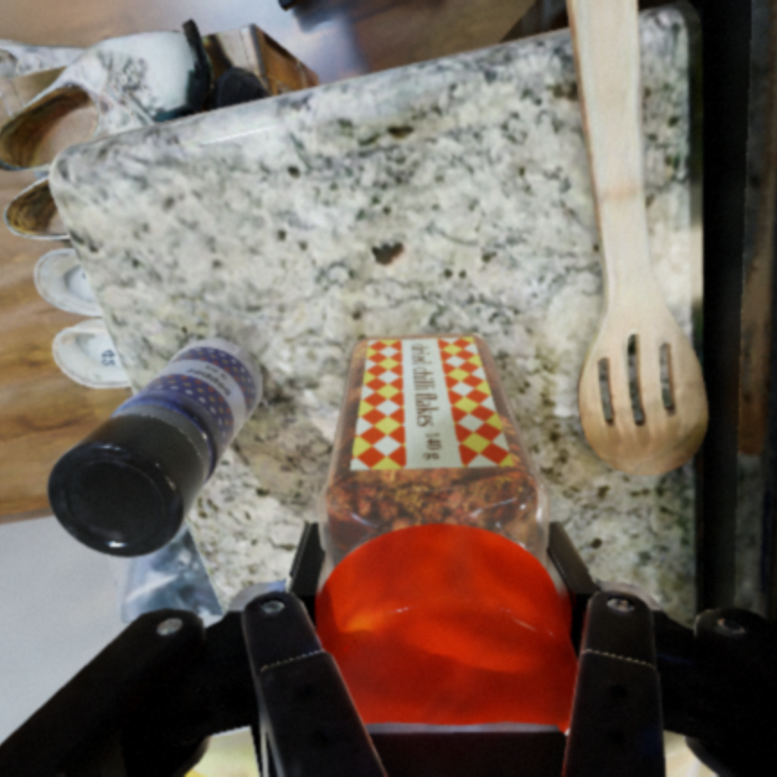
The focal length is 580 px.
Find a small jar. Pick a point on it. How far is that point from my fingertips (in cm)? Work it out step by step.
Where the fingertips would meet: at (430, 549), depth ≈ 16.3 cm
Small jar: at (229, 378), depth ≈ 25.1 cm
Forward = object depth - fingertip depth = 25.1 - 16.3 = 8.8 cm
Right of the fingertips ≈ -8.2 cm
Down from the fingertips ≈ -5.0 cm
Distance = sqrt(forward^2 + right^2 + down^2) = sqrt(8.8^2 + (-8.2)^2 + (-5.0)^2) = 13.0 cm
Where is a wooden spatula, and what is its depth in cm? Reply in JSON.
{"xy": [626, 247], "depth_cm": 25.4}
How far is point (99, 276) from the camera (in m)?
0.271
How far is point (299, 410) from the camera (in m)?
0.296
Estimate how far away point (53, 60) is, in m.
0.920
